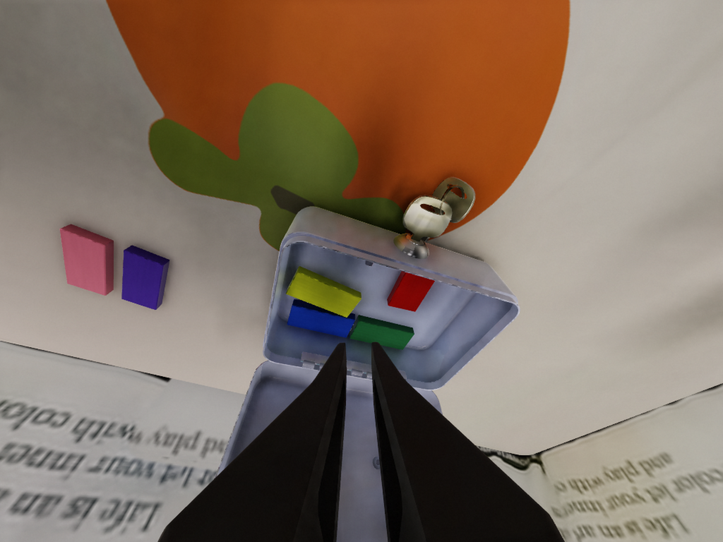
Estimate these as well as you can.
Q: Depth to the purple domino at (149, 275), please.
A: 0.144 m or so.
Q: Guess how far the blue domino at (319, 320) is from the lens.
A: Around 0.163 m.
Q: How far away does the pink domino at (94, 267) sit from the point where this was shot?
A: Maybe 0.140 m.
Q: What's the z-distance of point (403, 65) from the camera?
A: The depth is 0.094 m.
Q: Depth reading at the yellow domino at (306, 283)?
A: 0.144 m.
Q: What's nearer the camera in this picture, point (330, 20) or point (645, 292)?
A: Should be point (330, 20).
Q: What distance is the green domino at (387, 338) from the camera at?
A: It's roughly 0.176 m from the lens.
